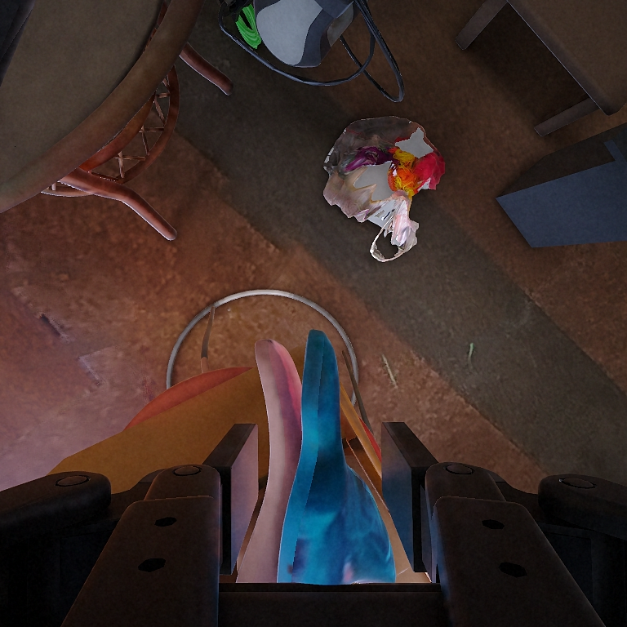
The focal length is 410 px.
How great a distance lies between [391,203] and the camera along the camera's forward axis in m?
0.70

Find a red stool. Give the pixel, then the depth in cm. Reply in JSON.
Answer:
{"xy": [157, 405], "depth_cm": 37.3}

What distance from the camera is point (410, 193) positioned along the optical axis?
726mm

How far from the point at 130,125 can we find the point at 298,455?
0.51 meters

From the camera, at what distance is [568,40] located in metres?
0.63

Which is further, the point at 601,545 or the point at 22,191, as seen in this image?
the point at 22,191

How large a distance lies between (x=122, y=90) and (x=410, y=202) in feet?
1.84

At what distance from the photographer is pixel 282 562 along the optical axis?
0.426 ft

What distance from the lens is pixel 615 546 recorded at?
0.06 meters

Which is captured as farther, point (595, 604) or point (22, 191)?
point (22, 191)

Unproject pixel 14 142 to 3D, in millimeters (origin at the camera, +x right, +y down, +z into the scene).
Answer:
(-182, -104, 249)

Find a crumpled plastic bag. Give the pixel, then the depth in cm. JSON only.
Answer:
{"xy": [374, 204], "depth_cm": 75.4}

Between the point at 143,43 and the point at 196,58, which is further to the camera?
the point at 196,58

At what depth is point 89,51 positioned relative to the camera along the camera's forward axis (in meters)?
0.25

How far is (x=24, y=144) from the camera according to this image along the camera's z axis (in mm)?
250

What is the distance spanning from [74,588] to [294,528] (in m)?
0.07

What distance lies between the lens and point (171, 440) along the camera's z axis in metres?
0.27

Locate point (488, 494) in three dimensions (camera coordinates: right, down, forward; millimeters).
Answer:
(27, 28, 64)

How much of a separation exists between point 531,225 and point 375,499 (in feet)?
2.56
